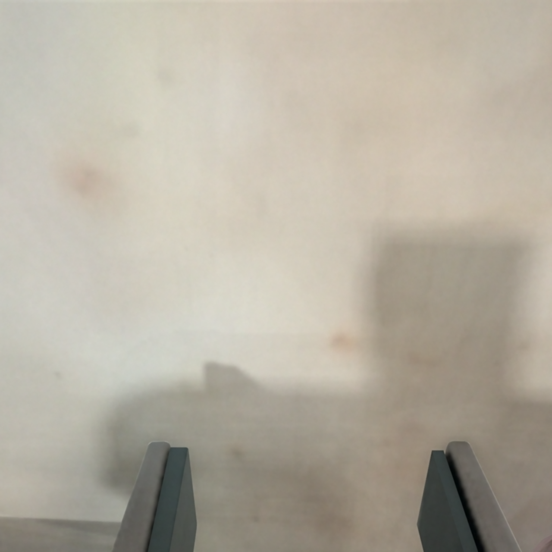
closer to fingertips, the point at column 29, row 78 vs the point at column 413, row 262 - The point at column 413, row 262
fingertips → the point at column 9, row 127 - 83 mm
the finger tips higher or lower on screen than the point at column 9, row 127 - Lower
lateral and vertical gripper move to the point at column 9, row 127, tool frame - 52 mm to the left, 57 mm up
